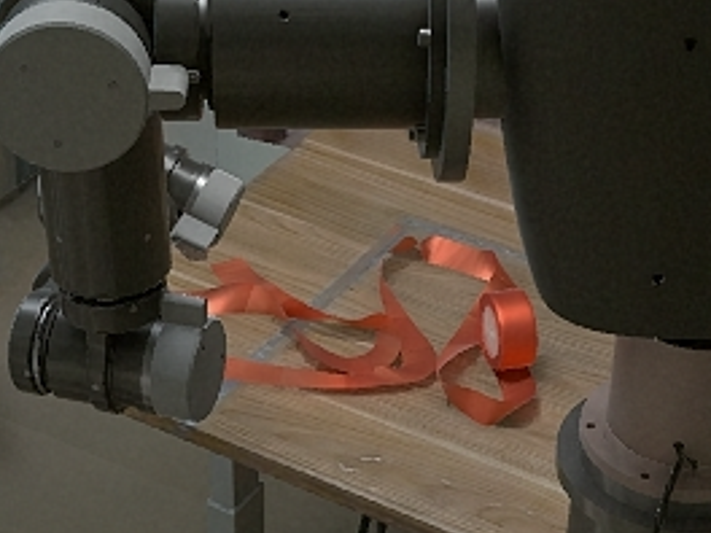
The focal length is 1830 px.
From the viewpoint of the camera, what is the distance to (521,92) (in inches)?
41.11

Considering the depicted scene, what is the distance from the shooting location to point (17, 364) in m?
1.261

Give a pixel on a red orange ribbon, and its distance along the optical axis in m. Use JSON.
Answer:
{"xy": [515, 335], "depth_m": 1.943}

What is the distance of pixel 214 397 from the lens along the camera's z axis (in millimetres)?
1281

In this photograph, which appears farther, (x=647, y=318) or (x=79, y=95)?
(x=647, y=318)

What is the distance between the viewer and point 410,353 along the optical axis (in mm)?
2006

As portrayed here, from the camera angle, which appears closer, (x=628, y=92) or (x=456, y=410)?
(x=628, y=92)

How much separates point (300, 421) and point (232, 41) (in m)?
0.924

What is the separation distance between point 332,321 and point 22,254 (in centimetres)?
178.9

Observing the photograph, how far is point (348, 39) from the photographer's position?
1.044 meters

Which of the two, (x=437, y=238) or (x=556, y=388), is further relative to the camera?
(x=437, y=238)

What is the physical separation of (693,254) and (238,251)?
45.53 inches

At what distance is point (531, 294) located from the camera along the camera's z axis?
211.9cm

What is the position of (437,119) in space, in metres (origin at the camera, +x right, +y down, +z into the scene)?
(0.047, -0.084, 1.049)

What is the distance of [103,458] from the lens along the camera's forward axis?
3206 millimetres

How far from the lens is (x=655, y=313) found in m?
1.101

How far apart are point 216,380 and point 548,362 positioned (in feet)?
2.604

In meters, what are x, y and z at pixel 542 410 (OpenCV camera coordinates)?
(0.198, 0.152, 1.942)
